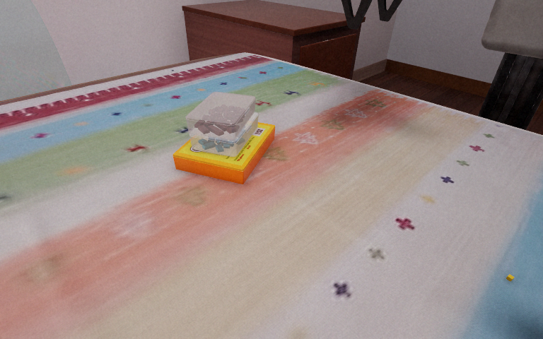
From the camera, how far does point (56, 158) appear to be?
428mm

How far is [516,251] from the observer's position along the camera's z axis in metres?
0.312

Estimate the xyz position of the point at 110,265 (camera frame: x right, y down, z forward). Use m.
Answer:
(-0.146, 0.088, 0.286)

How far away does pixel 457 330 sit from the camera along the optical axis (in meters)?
0.244

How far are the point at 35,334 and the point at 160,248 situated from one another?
10.8cm

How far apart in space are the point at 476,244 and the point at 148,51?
154.2 centimetres

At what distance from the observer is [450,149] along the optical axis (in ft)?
1.561

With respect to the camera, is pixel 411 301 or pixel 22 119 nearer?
pixel 411 301

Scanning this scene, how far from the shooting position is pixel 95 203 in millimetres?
355

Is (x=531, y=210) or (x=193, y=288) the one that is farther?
(x=531, y=210)

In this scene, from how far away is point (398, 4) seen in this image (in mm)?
469

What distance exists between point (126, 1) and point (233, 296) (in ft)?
4.800

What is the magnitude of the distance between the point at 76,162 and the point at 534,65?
876 mm

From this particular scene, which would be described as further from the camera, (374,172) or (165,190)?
(374,172)

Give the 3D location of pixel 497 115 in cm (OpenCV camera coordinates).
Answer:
(53.5, -12.8, 74.4)

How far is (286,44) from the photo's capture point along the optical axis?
3.721 ft

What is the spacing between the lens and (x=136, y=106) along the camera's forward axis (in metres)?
0.575
